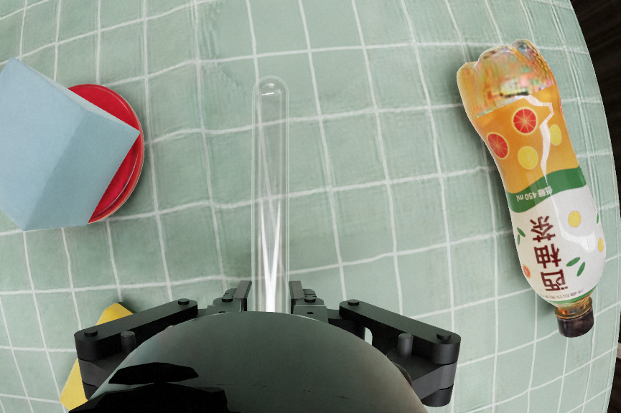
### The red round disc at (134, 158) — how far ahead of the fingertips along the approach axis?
Around 33 millimeters forward.

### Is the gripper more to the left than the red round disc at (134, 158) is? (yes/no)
no

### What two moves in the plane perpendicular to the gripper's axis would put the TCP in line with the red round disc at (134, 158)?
Shift 87 millimeters left and 80 millimeters up.

